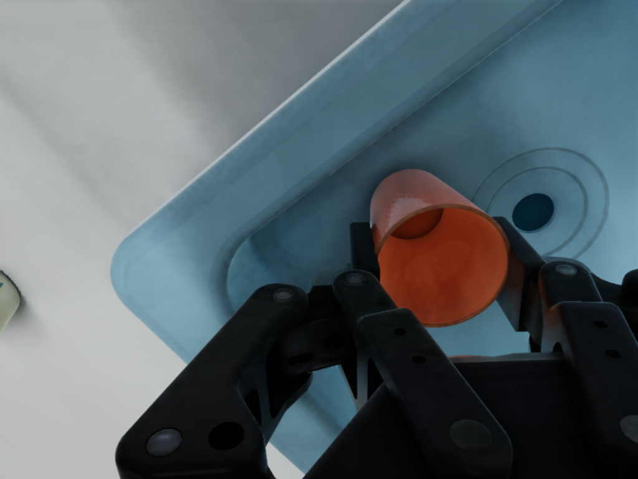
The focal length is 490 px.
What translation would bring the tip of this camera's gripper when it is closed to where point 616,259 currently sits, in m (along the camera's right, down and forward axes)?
(0.092, 0.008, 0.041)

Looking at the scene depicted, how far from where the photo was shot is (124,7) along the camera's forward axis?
0.206 m

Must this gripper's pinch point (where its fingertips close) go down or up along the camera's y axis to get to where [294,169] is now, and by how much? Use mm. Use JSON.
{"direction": "up", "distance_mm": 20}

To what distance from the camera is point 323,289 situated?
132mm

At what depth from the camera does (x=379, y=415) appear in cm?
8.5

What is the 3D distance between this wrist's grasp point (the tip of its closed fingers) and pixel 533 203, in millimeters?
99

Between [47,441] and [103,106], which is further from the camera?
[47,441]

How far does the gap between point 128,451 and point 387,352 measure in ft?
0.152

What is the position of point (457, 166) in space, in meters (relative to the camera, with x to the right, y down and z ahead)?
(0.055, -0.029, 0.193)

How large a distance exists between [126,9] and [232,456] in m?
0.197

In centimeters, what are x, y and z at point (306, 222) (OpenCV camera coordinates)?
(-0.5, -0.7, 20.2)

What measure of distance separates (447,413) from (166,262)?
99 millimetres

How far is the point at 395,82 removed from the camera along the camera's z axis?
12.4cm

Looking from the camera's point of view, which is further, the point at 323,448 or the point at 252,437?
the point at 323,448

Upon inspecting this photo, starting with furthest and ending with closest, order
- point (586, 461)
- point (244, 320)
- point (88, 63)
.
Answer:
1. point (88, 63)
2. point (244, 320)
3. point (586, 461)

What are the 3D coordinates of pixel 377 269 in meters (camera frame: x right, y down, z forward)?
(0.016, 0.008, 0.133)

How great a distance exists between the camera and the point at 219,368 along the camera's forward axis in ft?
0.312

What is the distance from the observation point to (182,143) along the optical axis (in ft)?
0.756

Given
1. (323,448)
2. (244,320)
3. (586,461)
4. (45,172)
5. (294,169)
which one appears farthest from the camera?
(45,172)

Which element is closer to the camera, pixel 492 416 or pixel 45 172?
pixel 492 416

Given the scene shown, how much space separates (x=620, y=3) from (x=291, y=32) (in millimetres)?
123

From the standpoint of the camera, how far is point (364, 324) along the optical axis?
3.92 inches

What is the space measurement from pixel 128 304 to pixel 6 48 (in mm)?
142

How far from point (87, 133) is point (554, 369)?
8.55 inches

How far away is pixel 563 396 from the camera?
8.6 cm

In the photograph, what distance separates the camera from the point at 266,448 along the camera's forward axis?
31.3 centimetres

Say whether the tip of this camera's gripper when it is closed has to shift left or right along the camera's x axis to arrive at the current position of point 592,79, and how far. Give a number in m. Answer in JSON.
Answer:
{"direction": "right", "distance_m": 0.064}
